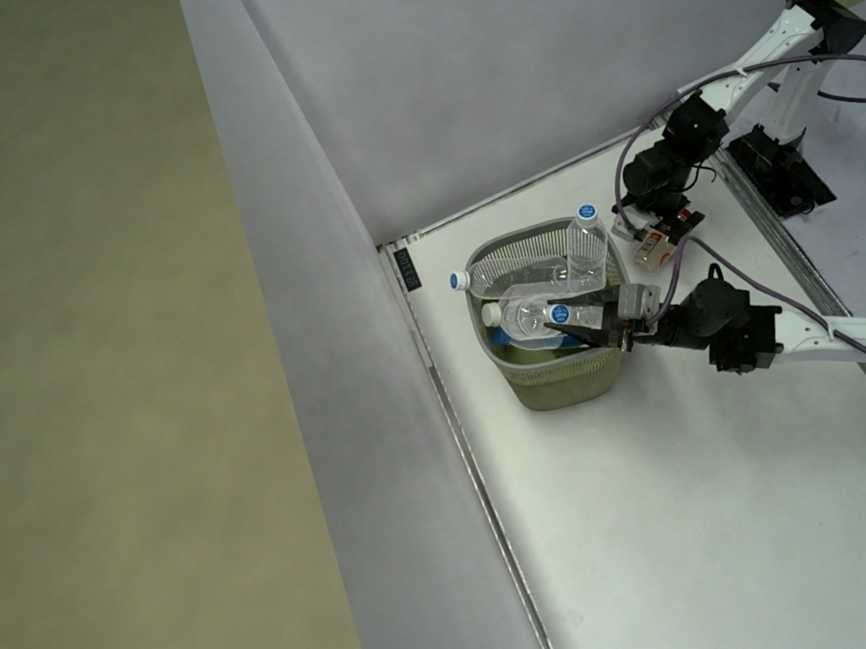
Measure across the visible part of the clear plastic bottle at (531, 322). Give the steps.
Physical size ≈ 6.5 cm
Endpoints: (530, 297), (533, 338)
Apparent size = √((533 − 530)² + (338 − 297)²) = 41 px
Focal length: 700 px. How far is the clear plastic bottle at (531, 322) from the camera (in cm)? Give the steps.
Distance = focal length × physical size / apparent size = 700 × 6.5 / 41 = 111.0 cm
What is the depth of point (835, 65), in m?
1.50
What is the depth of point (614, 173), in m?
1.52
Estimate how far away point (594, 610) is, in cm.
118.9
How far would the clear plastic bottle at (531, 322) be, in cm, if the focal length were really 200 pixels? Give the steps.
Distance = focal length × physical size / apparent size = 200 × 6.5 / 41 = 31.7 cm
